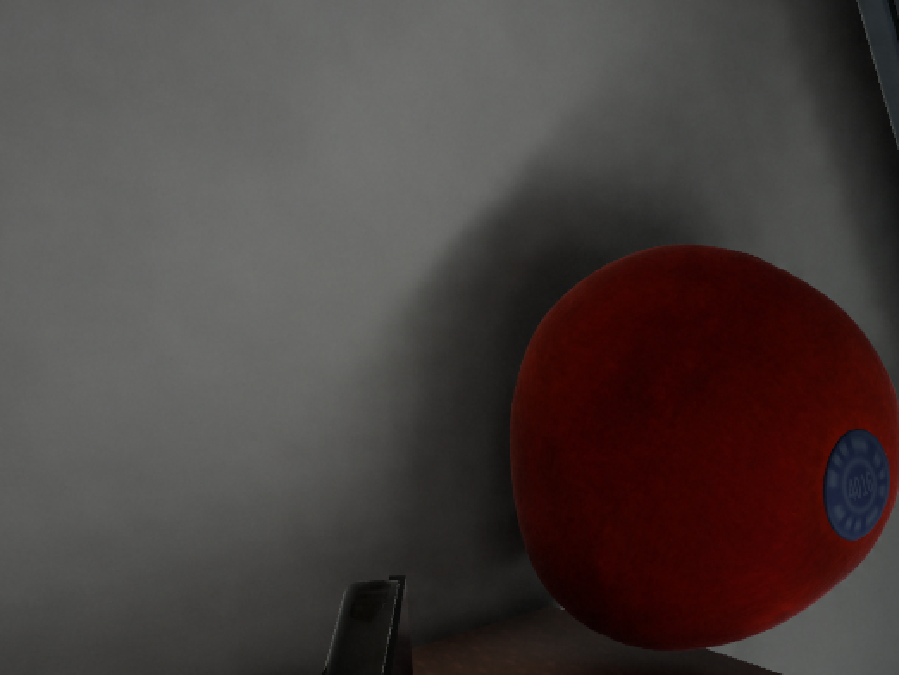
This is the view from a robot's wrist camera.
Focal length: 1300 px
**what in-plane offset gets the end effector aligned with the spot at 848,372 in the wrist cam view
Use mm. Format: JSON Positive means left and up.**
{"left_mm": -36, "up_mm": 6}

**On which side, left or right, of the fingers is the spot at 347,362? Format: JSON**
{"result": "left"}

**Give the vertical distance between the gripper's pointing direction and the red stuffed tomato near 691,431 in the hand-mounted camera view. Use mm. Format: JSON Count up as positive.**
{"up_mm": 1}

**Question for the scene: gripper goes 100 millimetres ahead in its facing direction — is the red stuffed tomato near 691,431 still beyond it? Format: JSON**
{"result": false}

